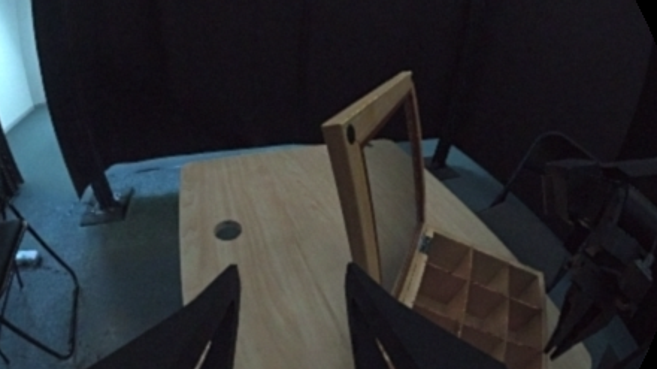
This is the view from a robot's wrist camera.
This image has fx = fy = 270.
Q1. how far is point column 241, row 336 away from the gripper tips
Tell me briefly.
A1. 25.3 centimetres, roughly.

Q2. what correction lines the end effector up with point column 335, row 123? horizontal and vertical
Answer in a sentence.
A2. Shift 2.2 centimetres to the right and 5.1 centimetres up.

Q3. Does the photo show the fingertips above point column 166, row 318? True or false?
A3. True.

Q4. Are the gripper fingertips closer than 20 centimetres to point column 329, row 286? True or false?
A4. False

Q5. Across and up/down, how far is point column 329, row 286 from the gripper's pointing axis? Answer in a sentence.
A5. Aligning the claw with point column 329, row 286 in the tool frame takes 5.6 centimetres to the right and 21.4 centimetres down.

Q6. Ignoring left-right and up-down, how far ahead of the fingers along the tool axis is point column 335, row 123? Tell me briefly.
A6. 5.1 centimetres in the pointing direction.

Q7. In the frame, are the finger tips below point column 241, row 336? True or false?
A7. False.

